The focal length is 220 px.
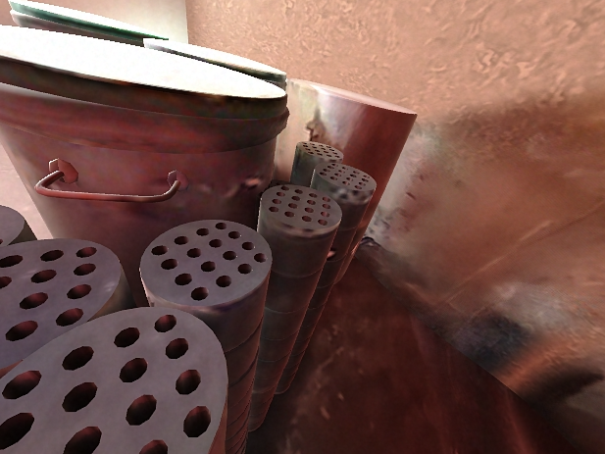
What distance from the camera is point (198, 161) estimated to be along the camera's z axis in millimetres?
273

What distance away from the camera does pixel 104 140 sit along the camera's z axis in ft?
0.712

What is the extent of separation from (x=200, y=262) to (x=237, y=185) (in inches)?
6.86

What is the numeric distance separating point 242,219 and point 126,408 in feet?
0.947

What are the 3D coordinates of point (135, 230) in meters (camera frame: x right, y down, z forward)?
(-0.213, 0.005, 0.293)

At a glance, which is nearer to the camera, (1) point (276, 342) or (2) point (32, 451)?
(2) point (32, 451)

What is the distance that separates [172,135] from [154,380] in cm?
21.1

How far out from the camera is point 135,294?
35.9 centimetres

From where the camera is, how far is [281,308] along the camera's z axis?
31.3 centimetres

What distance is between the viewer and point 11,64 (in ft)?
0.606

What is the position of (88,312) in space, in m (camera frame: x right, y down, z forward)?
(-0.127, 0.051, 0.137)

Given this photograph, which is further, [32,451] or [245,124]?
[245,124]

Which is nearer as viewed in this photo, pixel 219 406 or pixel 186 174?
pixel 219 406

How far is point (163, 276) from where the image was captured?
164 mm

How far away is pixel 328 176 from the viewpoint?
0.334 meters

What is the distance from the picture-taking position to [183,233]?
203mm

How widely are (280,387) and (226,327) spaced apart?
698 millimetres
